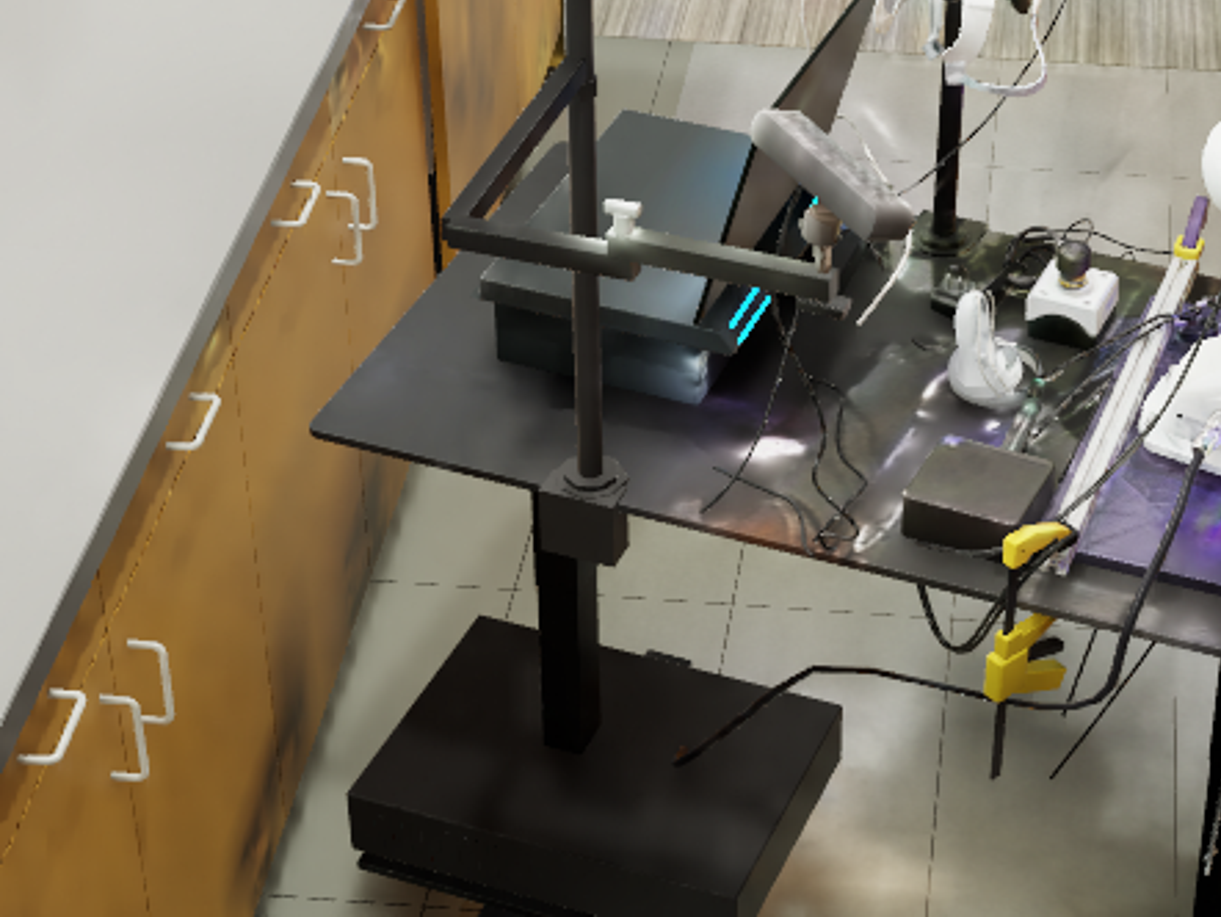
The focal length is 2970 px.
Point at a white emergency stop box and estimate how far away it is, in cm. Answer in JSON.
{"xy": [1081, 307], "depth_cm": 309.0}
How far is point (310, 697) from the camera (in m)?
3.65
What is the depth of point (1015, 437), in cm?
292.6
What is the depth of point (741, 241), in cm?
295.8
